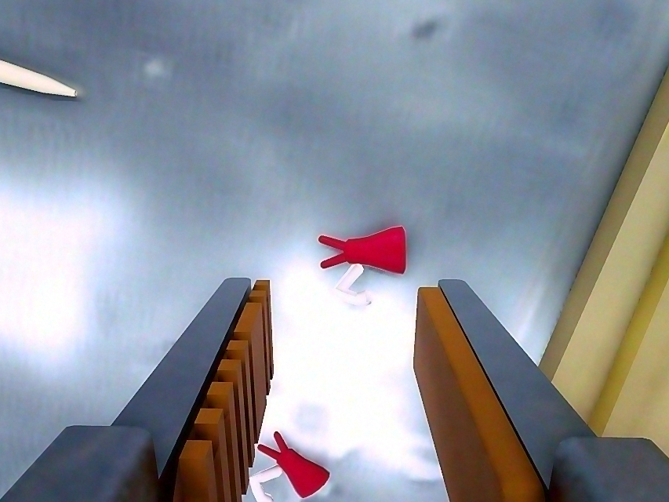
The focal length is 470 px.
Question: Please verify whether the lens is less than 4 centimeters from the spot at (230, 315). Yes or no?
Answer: no

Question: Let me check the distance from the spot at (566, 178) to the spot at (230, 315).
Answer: 60 millimeters

